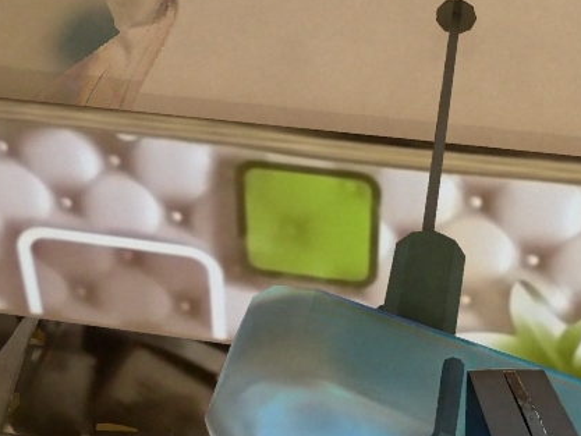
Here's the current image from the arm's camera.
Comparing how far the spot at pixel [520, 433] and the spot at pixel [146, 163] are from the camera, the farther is the spot at pixel [146, 163].
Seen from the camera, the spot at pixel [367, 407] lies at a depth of 0.277 m.
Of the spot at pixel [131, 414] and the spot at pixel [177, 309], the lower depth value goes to the spot at pixel [177, 309].
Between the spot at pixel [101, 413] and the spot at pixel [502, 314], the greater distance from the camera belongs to the spot at pixel [101, 413].
